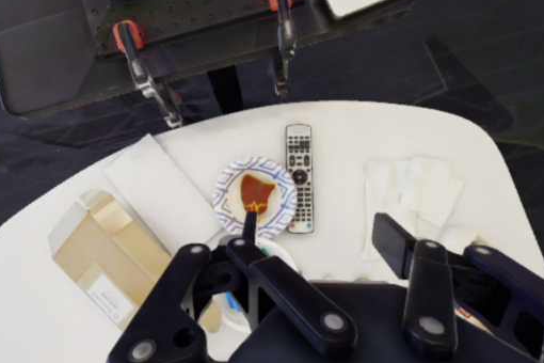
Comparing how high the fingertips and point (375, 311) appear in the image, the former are higher.
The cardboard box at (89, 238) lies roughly 403 millimeters from the fingertips.
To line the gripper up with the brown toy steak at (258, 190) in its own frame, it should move 44 millimeters left and 78 millimeters down.
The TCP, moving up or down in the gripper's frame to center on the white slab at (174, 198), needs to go 95 millimeters down.
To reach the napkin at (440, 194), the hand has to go right.
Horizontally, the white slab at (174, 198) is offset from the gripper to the left.
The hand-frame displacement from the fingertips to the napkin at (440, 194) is 310 millimeters right, 92 millimeters down and 311 millimeters forward.
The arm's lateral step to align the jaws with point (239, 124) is 84 millimeters left.
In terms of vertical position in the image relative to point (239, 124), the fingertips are further down.
